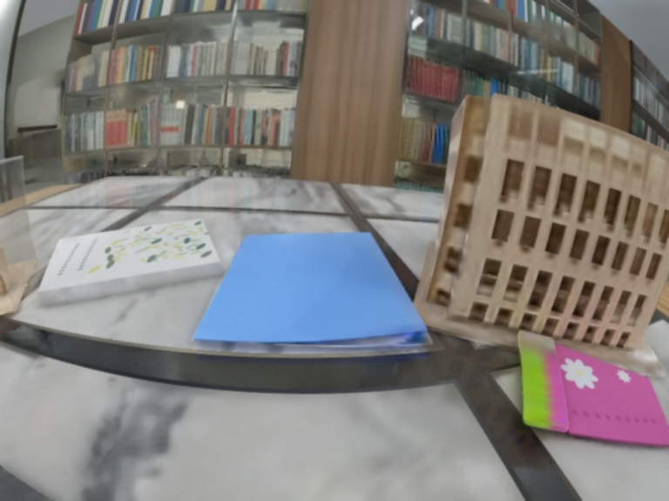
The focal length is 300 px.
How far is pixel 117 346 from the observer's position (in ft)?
0.75

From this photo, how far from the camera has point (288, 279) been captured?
37.8 centimetres

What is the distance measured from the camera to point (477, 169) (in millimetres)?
303

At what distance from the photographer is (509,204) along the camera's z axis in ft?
0.90

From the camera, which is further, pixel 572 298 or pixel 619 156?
pixel 572 298

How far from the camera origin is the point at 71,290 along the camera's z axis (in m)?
0.27

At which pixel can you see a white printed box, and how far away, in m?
(179,243), 0.434 m

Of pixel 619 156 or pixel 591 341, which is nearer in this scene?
pixel 619 156

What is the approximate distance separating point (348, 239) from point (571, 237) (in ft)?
1.19

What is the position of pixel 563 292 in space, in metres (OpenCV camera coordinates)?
(0.262, 0.048, 0.274)

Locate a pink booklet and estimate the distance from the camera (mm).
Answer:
(565, 395), 206 mm

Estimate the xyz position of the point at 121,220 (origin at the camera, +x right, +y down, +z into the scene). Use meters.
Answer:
(-0.502, -0.071, 0.584)

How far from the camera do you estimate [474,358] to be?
277mm

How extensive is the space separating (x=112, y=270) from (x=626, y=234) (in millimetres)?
631

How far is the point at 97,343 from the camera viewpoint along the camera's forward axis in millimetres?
225

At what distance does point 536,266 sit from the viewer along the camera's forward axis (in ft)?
0.91

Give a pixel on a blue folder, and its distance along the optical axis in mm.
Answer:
[312,303], 329 mm

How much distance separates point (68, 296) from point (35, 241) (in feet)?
1.12

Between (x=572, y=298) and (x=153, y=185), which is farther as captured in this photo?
(x=153, y=185)
